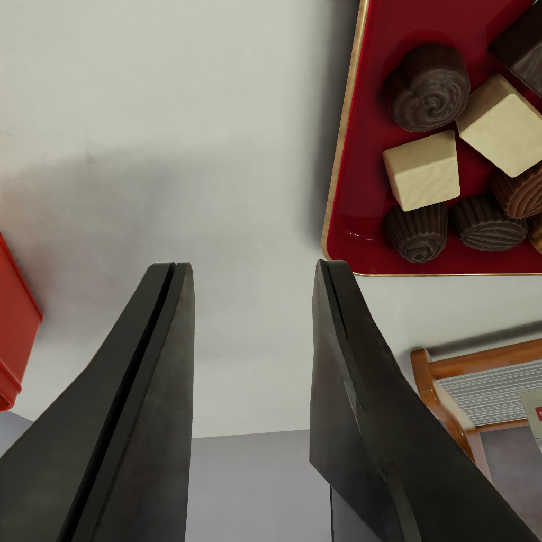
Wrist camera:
To get my fingers lined up with the dark chocolate located at (407, 92), which way and how far do I move sideways, in centimeters? Format: JSON Positive means right.
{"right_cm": 4.9}
Looking at this frame, how far are the fingertips from the white chocolate located at (509, 144), in centimeters? Format: JSON
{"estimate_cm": 13.2}
Lateral shift needed to align the end effector with the spot at pixel (292, 294), in centimeters? Format: JSON Count right as positive.
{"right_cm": 1.7}
How far do the arm's fingertips sit from the spot at pixel (255, 71), in centimeters? Format: JSON
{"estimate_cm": 10.5}
Determine whether the spot at pixel (264, 425) is within 60 cm of the end-effector fingertips. Format: JSON
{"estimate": true}
